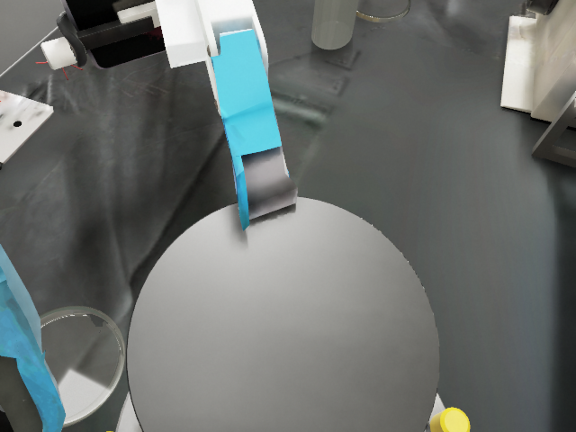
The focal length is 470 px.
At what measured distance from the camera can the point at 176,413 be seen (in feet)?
0.767

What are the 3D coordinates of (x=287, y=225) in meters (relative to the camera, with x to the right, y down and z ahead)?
(0.000, 0.006, 0.275)

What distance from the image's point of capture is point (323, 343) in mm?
254

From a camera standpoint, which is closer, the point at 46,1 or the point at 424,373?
the point at 424,373

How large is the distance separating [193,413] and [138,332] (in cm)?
5.0

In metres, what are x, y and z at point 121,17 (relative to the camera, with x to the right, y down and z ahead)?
(-0.119, -0.142, 0.335)

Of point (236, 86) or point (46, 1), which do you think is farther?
point (46, 1)

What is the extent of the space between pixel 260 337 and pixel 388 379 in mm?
72

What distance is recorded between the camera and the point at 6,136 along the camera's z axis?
49.7 cm

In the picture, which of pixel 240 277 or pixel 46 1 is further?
pixel 46 1

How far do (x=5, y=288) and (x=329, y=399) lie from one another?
0.527ft

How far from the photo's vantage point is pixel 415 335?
0.857ft

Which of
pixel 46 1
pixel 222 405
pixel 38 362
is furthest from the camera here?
pixel 46 1

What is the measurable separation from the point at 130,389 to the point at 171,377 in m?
0.021

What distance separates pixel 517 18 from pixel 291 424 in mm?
639

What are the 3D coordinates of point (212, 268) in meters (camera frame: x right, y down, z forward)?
(-0.042, 0.029, 0.261)

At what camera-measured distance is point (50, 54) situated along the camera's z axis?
0.322 metres

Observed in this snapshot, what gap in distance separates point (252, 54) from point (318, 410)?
0.195m

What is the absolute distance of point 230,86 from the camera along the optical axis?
0.257 meters

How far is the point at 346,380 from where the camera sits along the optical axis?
24.9 cm

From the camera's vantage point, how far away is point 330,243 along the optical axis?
27.4cm

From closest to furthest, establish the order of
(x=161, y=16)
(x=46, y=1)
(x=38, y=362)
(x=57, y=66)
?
1. (x=38, y=362)
2. (x=161, y=16)
3. (x=57, y=66)
4. (x=46, y=1)

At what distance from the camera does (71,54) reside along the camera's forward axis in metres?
0.327
